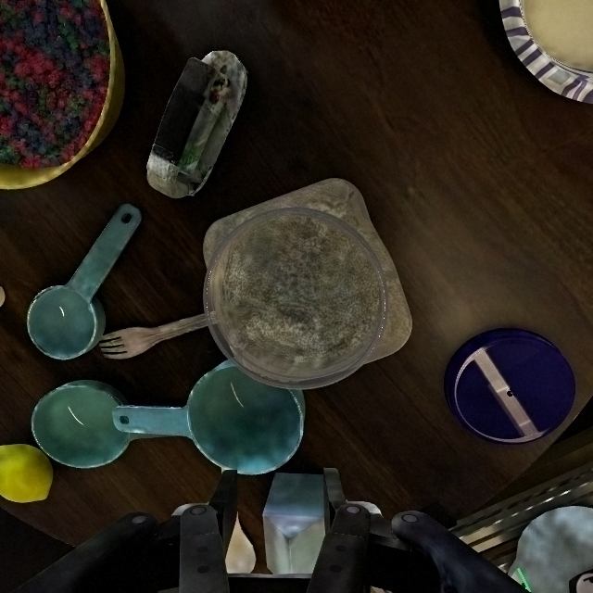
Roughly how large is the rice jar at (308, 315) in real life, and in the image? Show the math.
Real span: about 9.5 cm
Edges: (265, 201), (334, 383)
Span in the image = sqrt((334 - 265)^2 + (383 - 201)^2) = 195 px
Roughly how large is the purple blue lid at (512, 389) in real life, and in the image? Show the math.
Real span: about 9.5 cm
Edges: (465, 342), (553, 430)
Span in the image = sqrt((553 - 465)^2 + (430 - 342)^2) = 124 px
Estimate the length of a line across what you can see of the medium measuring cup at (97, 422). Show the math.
Real span: about 7.9 cm
Edges: (80, 379), (113, 460)
Span in the image = sqrt((113 - 80)^2 + (460 - 379)^2) = 87 px
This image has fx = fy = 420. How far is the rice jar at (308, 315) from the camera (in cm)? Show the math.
Distance = focal length * real span / span in the image = 420 * 9.5 / 195 = 20.5 cm
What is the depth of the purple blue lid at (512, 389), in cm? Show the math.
Distance = focal length * real span / span in the image = 420 * 9.5 / 124 = 32.2 cm
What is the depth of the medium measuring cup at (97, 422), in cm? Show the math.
Distance = focal length * real span / span in the image = 420 * 7.9 / 87 = 38.1 cm
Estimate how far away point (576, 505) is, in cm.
57.7
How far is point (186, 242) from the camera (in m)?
0.357
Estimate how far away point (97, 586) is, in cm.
12.0
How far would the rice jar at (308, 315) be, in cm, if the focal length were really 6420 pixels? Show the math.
Distance = focal length * real span / span in the image = 6420 * 9.5 / 195 = 312.8 cm
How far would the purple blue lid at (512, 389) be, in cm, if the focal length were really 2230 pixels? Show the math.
Distance = focal length * real span / span in the image = 2230 * 9.5 / 124 = 170.8 cm
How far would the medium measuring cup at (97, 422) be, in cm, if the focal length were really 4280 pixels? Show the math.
Distance = focal length * real span / span in the image = 4280 * 7.9 / 87 = 388.6 cm
